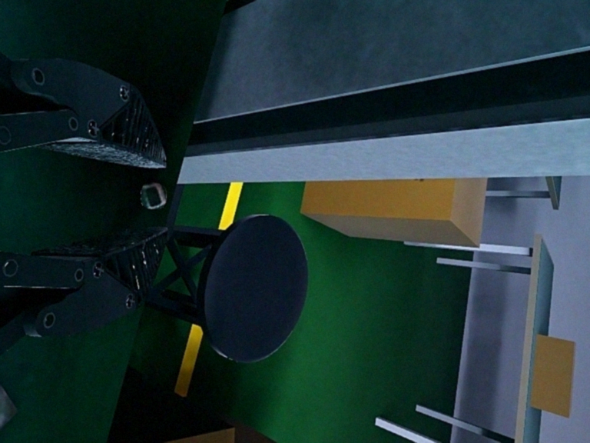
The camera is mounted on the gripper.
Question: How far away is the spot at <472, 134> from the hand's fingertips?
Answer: 16.5 cm.

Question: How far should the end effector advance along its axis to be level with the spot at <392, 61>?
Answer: 3.0 cm.

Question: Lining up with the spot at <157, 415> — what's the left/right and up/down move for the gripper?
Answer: 13.9 cm to the left, 29.1 cm down.

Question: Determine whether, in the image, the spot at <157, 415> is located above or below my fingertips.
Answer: Below.

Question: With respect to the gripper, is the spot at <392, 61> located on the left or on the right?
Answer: Right.

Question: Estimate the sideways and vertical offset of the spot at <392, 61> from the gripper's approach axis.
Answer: 12.3 cm to the right, 7.5 cm up.

